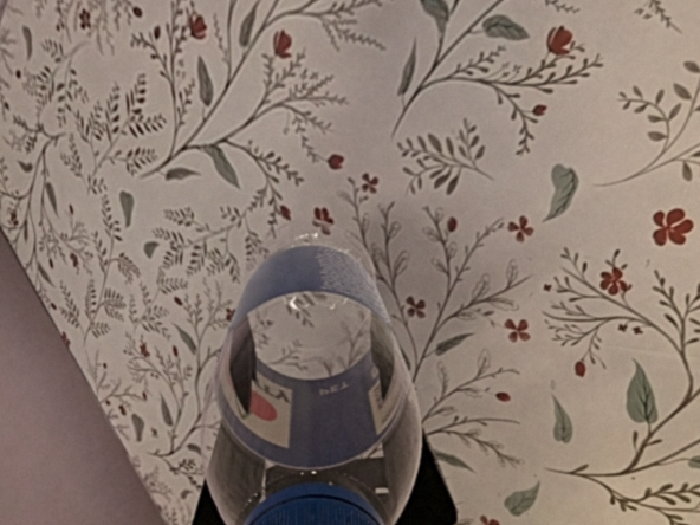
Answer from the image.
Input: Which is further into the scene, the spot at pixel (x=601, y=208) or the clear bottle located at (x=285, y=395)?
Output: the spot at pixel (x=601, y=208)
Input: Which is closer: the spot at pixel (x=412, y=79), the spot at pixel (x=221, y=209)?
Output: the spot at pixel (x=412, y=79)
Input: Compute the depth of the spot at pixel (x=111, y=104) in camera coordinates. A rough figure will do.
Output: 51 cm
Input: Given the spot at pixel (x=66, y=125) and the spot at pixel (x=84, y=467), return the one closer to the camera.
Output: the spot at pixel (x=66, y=125)
